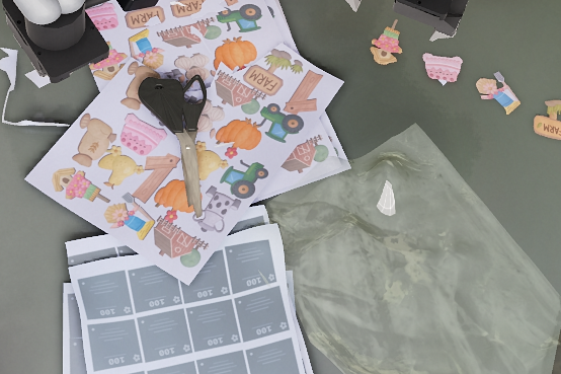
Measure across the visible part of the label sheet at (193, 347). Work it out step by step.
Real size ~ 20.7 cm
Edge pixels: (87, 368), (294, 328)
Size in pixels = sqrt((294 - 87)**2 + (368 - 328)**2) = 211 px
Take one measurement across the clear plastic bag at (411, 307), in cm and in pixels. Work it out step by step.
Real size ~ 24.4 cm
Edge pixels: (339, 369), (505, 229)
Size in pixels = sqrt((505 - 339)**2 + (369 - 229)**2) = 217 px
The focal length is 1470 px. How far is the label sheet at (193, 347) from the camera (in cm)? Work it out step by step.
Distance from the camera = focal length * real size / size in pixels = 1470 * 20.7 / 211 = 144.2 cm
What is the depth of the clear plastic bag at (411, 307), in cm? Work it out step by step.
Distance from the camera = focal length * real size / size in pixels = 1470 * 24.4 / 217 = 165.3 cm
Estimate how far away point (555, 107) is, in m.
1.71
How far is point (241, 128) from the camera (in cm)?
160.5
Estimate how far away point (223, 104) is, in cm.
161.4
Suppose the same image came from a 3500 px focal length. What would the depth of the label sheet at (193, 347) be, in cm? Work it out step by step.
Distance from the camera = focal length * real size / size in pixels = 3500 * 20.7 / 211 = 343.4 cm
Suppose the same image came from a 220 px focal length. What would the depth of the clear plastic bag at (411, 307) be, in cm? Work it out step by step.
Distance from the camera = focal length * real size / size in pixels = 220 * 24.4 / 217 = 24.7 cm
